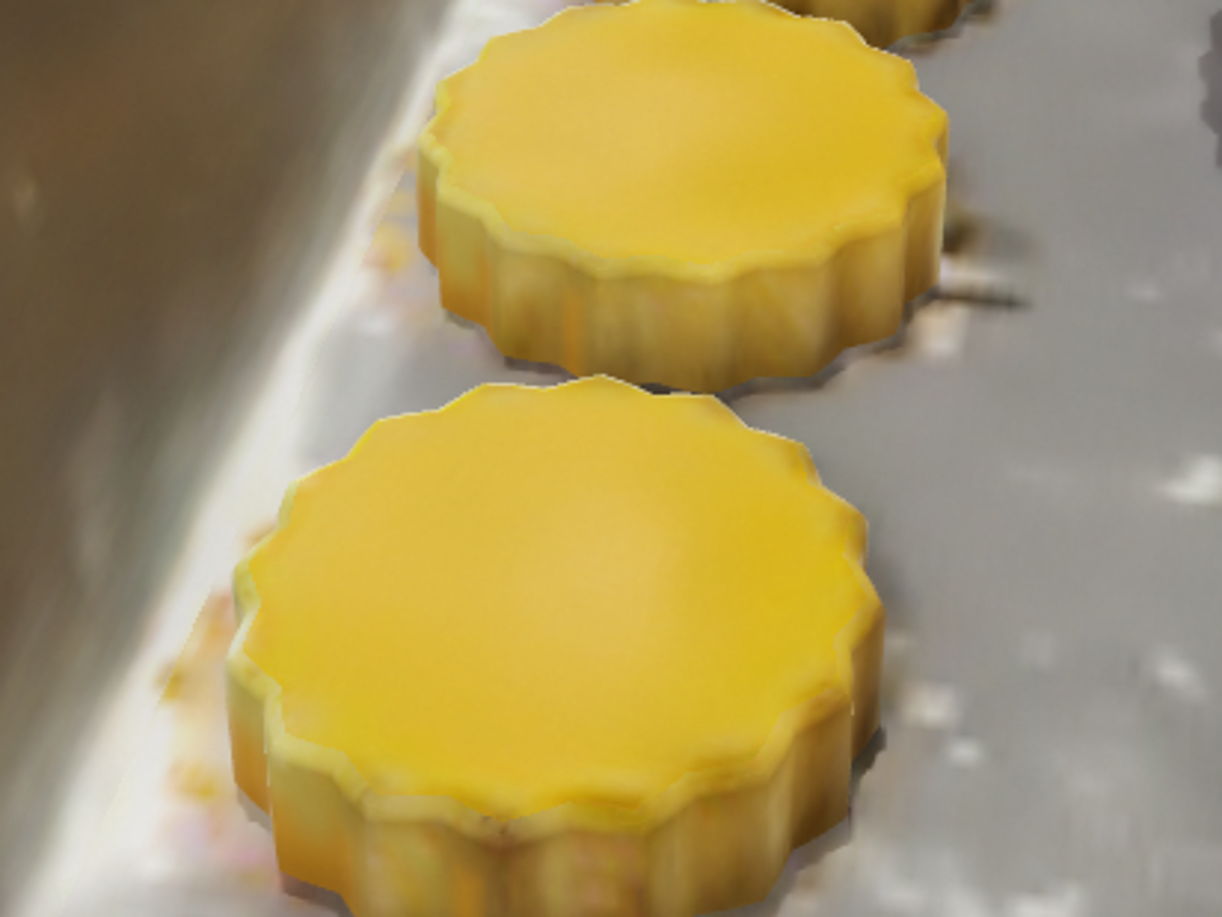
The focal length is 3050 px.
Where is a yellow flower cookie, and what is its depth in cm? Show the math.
Location: (710, 218)
Edges: (415, 175), (942, 211)
Size in the image = √((942 − 415)² + (211 − 175)²) = 528 px
True size ≈ 3.5 cm
Distance from the camera = focal length × true size ÷ size in the image = 3050 × 3.5 ÷ 528 = 20.2 cm
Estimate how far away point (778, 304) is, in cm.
19.1
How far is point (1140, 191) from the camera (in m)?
0.213
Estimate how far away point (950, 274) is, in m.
0.204
